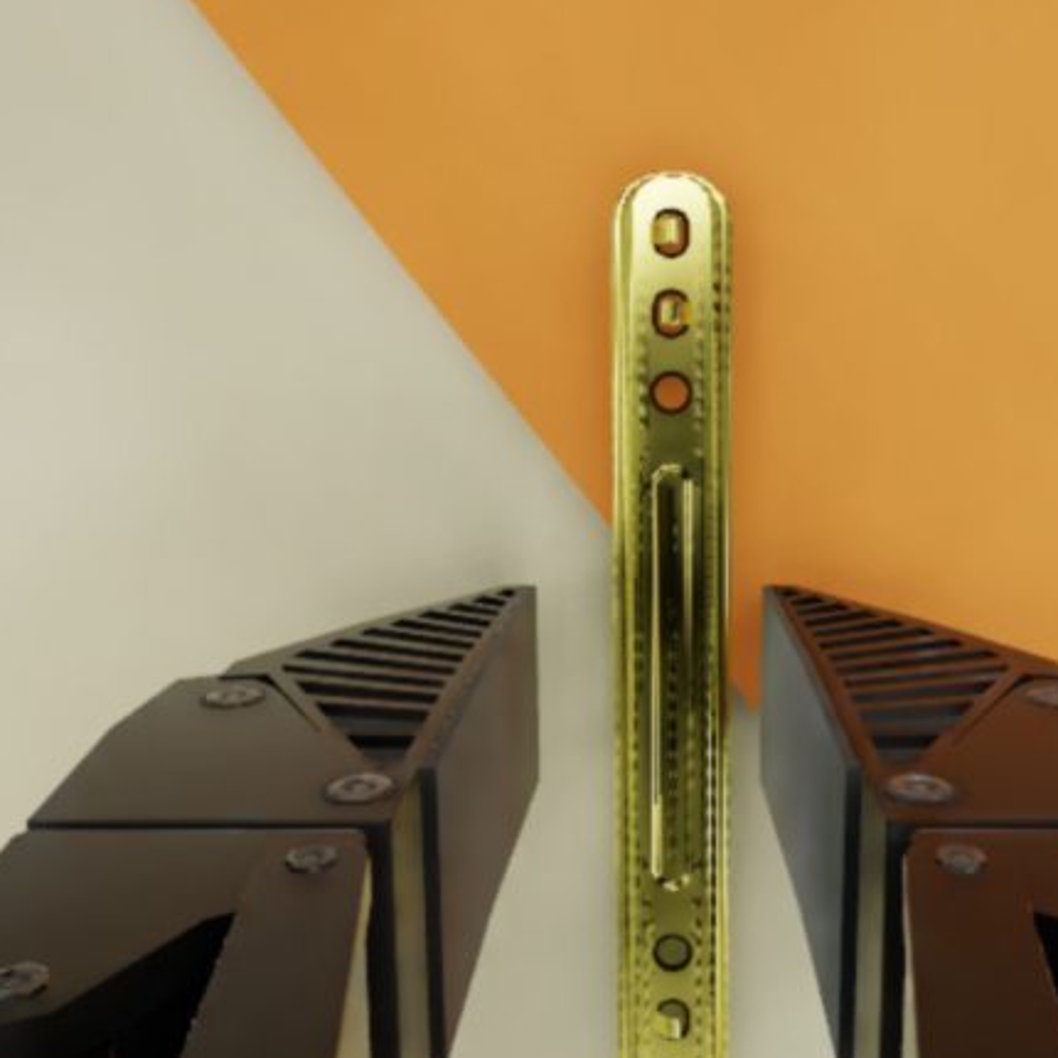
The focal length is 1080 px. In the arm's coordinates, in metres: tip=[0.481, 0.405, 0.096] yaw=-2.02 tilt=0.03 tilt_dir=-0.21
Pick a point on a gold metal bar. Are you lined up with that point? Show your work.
Gold metal bar: at (665, 867)
Where the gripper would land: (650, 672)
Gap right in the image ≈ 0.002 m
Gap up in the image ≈ -0.029 m
Image right, in the arm's axes = (cos(yaw), sin(yaw)) = (cos(-2.02), sin(-2.02)) = (-0.434, -0.901)
Image up, in the arm's axes = (-sin(yaw), cos(yaw)) = (0.901, -0.434)
Move = gap right · image right + gap up · image up = 0.002 · (-0.434, -0.901) + (-0.029) · (0.901, -0.434) = (-0.027, 0.011) m
Target = tip + move = (0.481, 0.405) + (-0.027, 0.011) = (0.454, 0.416) m
Distance to move = √((-0.027)² + 0.011²) = 0.029 m
Lined up (within 0.02 m)? 0.029 ≥ 0.02, so no
